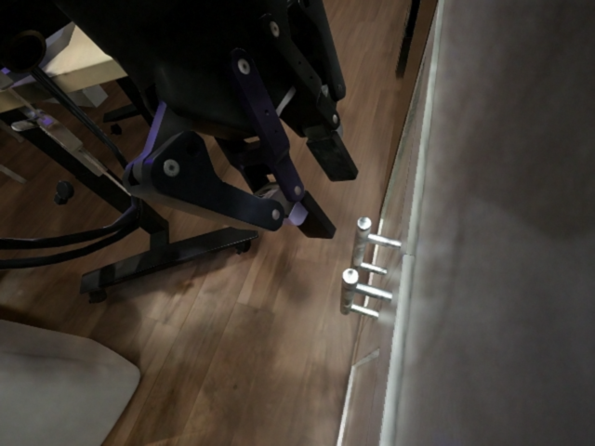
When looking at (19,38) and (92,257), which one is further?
(92,257)

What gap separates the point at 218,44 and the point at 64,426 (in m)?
0.905

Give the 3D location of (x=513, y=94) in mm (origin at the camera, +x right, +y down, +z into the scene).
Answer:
(64, -38, 77)

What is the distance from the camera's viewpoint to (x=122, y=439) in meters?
0.748

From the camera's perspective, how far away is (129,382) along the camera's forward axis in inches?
30.50

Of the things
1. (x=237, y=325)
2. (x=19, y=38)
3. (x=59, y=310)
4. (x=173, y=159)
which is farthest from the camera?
(x=59, y=310)

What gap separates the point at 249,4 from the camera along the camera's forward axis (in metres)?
0.106

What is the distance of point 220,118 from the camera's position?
0.326 ft

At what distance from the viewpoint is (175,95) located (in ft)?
0.282

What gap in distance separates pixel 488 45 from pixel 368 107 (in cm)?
136.0

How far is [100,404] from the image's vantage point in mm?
690

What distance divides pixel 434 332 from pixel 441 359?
1.4cm

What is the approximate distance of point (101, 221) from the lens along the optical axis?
1180mm

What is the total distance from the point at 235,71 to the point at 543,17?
9.2cm

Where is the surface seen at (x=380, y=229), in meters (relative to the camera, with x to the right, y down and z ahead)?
(0.251, 0.021, 0.783)

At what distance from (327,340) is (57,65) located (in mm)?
855

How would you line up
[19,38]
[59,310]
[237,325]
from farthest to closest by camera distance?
[59,310] > [237,325] > [19,38]

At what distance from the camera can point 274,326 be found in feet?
2.791

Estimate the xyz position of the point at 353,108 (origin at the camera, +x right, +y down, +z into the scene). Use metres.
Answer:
(0.292, -0.596, 1.347)

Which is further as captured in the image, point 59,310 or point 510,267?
point 59,310

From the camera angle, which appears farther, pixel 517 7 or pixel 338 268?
pixel 338 268

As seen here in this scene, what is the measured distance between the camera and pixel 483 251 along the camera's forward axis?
0.074 metres

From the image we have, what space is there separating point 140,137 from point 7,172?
2.125 feet
